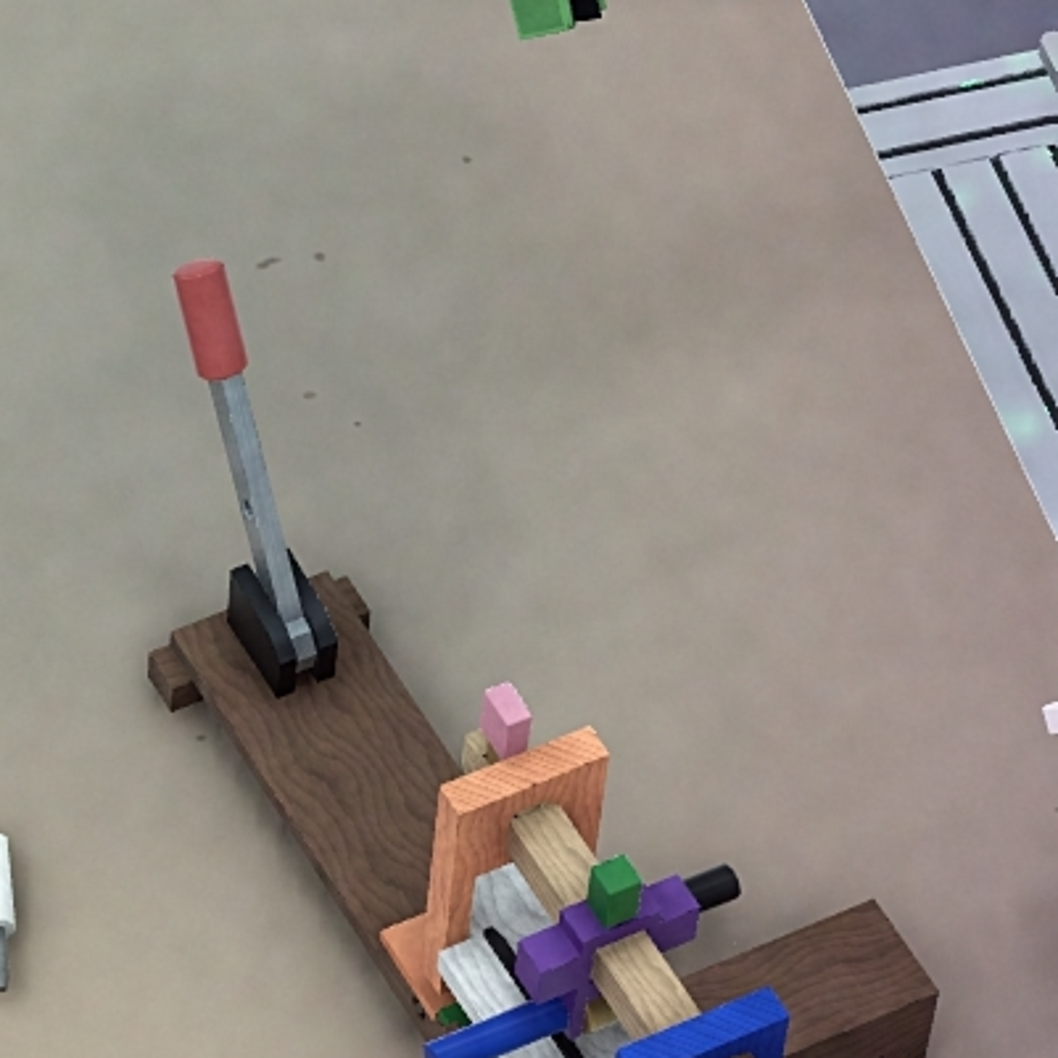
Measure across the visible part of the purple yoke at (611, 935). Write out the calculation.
True size ~ 7.7 cm
Endpoints: (533, 1002), (680, 878)
Apparent size = sqrt((680 - 533)**2 + (1002 - 878)**2) = 192 px
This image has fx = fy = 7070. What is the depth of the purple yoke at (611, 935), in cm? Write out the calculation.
Distance from the camera = focal length * true size / apparent size = 7070 * 7.7 / 192 = 283.5 cm
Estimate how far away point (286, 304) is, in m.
3.161
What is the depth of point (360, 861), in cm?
294.0
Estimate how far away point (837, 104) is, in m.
3.242
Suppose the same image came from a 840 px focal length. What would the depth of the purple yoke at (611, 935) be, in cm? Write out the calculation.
Distance from the camera = focal length * true size / apparent size = 840 * 7.7 / 192 = 33.7 cm
